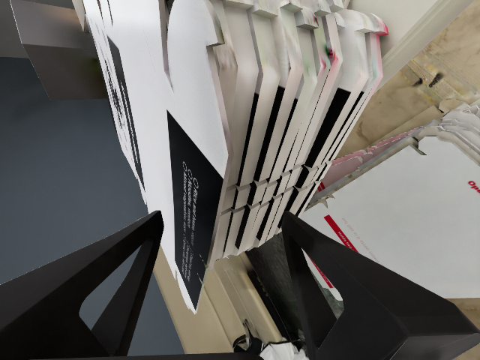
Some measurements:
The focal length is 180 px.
lateral offset of the flattened cardboard box located at (161,111) from the gripper fingers? Report lengths in centimeters. No need to be exact. Leave out the unit. Count right as positive. -> -3
How far should the fingers shift up or down, in the wrist frame, to be in line with the flattened cardboard box located at (161,111)? Report lengths in centimeters. No need to be exact. Leave out the unit. Use signs: + is up. -> +6
Should the TCP slide left or right to align with the surface at (328,103)? -> right
